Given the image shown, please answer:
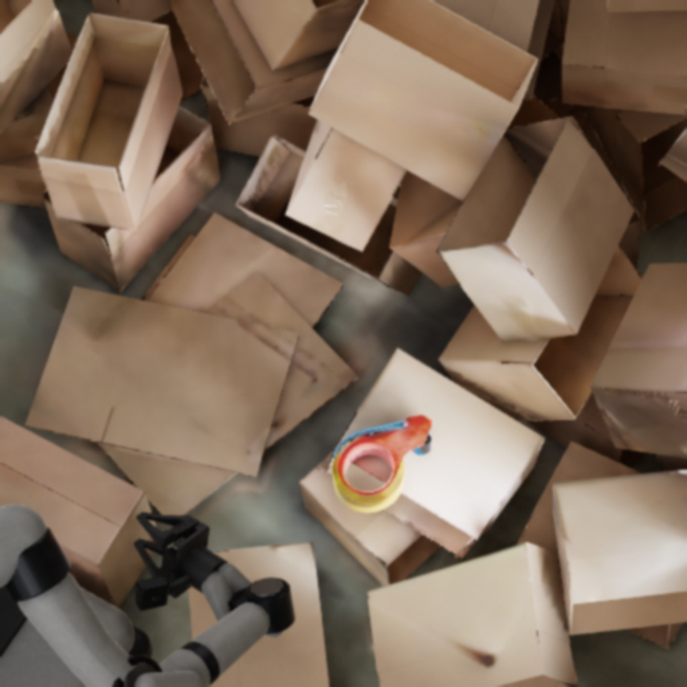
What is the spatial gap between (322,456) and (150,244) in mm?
458

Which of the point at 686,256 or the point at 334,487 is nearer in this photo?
the point at 334,487

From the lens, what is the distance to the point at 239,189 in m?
4.329

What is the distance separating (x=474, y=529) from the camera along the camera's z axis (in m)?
3.792

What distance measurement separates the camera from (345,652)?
3.956m

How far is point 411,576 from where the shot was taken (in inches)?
157.61

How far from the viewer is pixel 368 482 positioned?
3.934 metres

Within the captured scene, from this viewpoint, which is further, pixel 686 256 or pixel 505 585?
pixel 686 256

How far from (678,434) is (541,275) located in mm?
306

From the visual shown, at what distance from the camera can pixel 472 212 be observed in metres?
3.824

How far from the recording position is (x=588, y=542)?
3.728 meters

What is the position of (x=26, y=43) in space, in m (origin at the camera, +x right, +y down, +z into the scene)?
(-0.481, -0.455, 4.018)

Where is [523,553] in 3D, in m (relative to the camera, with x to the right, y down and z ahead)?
(0.255, 0.297, 3.743)

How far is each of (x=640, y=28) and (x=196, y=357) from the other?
0.860 metres

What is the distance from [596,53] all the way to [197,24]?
65.6cm

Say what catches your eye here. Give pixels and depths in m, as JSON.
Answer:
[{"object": "cardboard box", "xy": [384, 65], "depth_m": 3.707}, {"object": "flat carton", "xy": [216, 267], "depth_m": 4.239}]

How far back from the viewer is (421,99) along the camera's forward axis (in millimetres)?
3725
